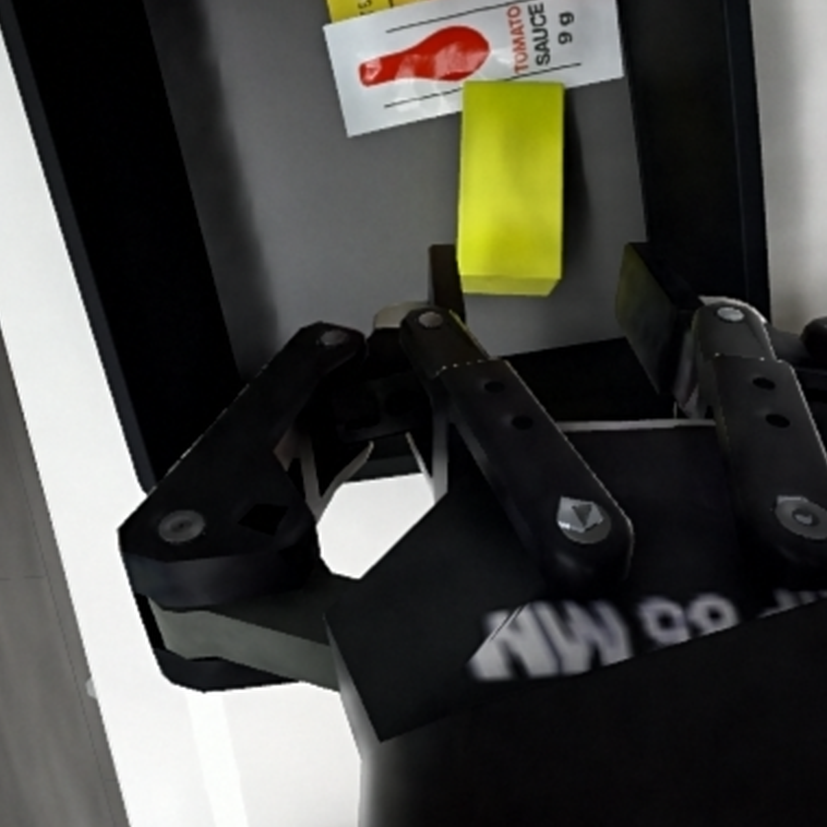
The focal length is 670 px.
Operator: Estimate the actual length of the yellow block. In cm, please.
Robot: 6.3
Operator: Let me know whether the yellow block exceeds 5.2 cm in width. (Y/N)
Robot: N
